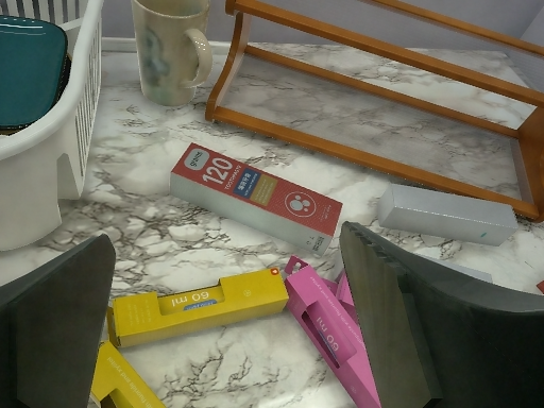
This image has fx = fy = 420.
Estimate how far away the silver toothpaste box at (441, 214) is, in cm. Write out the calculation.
Actual size ≈ 17.8 cm
Endpoints: (377, 203), (519, 228)
Apparent size = √((519 − 377)² + (228 − 203)²) = 144 px
Distance from the camera = focal length × actual size ÷ apparent size = 420 × 17.8 ÷ 144 = 51.9 cm
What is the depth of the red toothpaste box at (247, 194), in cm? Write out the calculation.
Actual size ≈ 19.5 cm
Endpoints: (175, 165), (335, 231)
Apparent size = √((335 − 175)² + (231 − 165)²) = 173 px
Distance from the camera = focal length × actual size ÷ apparent size = 420 × 19.5 ÷ 173 = 47.3 cm
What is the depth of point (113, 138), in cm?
53.6
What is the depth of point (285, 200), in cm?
47.9
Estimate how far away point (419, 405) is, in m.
0.093
